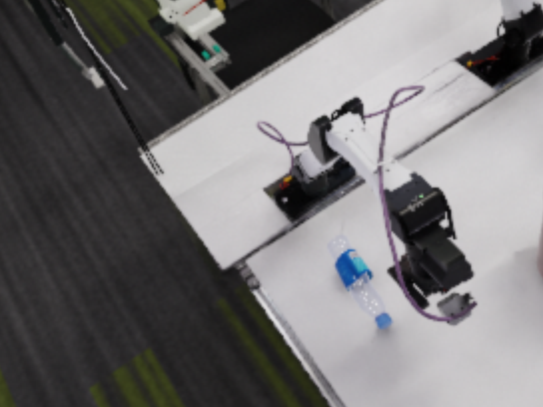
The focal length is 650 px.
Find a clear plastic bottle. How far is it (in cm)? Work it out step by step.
Pixel: (360, 288)
Edge pixels: (336, 235), (379, 320)
Size in the image = sqrt((379 - 336)**2 + (320 - 235)**2) = 95 px
Real size ~ 21.2 cm
Depth = focal length * real size / size in the image = 650 * 21.2 / 95 = 145.1 cm
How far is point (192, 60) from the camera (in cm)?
188.9
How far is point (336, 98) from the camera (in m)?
1.700
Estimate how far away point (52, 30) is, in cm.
121.1
